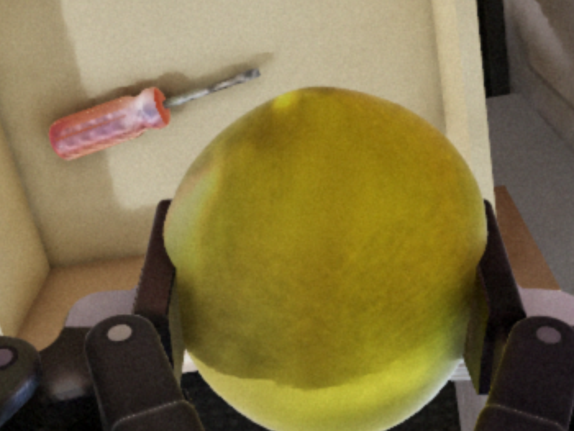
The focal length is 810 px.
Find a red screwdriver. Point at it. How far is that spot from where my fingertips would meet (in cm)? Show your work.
Where the fingertips would meet: pixel (322, 224), depth ≈ 18.3 cm
Red screwdriver: pixel (156, 112), depth ≈ 52.9 cm
Forward = object depth − fingertip depth = 52.9 − 18.3 = 34.6 cm
Right of the fingertips ≈ -9.5 cm
Down from the fingertips ≈ -4.2 cm
Total distance = √(forward² + right² + down²) = √(34.6² + (-9.5)² + (-4.2)²) = 36.1 cm
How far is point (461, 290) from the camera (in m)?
0.149
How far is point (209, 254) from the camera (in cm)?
14.5
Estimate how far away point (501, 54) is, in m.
1.011
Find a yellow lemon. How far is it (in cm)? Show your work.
Pixel: (276, 289)
Edges: (164, 230), (472, 295)
Apparent span = √((472 − 164)² + (295 − 230)²) = 315 px
Real span ≈ 5.9 cm
Depth = focal length × real span ÷ apparent span = 810 × 5.9 ÷ 315 = 15.2 cm
